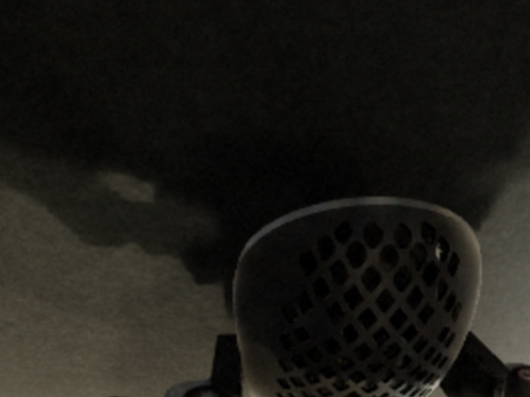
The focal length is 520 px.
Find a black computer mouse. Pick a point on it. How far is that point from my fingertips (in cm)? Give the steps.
Where the fingertips would meet: at (340, 351), depth ~ 16.7 cm
Black computer mouse: at (320, 283), depth ~ 12.0 cm
Forward = object depth - fingertip depth = 12.0 - 16.7 = -4.7 cm
Right of the fingertips ~ -1.3 cm
Down from the fingertips ~ -2.6 cm
Distance = sqrt(forward**2 + right**2 + down**2) = sqrt((-4.7)**2 + (-1.3)**2 + (-2.6)**2) = 5.5 cm
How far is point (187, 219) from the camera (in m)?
0.165
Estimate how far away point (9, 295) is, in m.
0.197
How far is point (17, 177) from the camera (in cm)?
14.7
